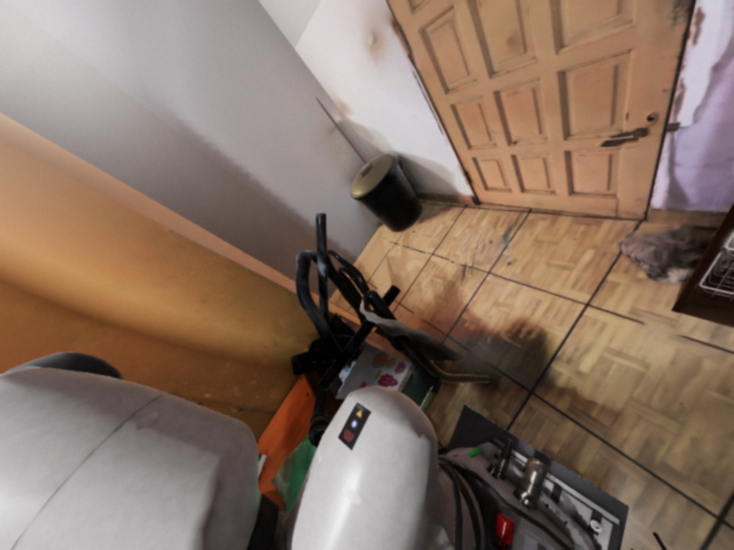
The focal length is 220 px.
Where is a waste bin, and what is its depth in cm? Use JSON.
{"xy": [371, 189], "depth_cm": 165.2}
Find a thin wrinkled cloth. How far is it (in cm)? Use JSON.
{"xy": [420, 336], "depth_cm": 60.1}
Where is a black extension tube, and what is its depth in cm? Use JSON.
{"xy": [365, 327], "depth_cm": 63.7}
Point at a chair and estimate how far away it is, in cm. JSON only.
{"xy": [426, 380], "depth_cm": 76.7}
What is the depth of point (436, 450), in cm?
19.3
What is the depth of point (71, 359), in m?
0.236
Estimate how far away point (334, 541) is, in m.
0.152
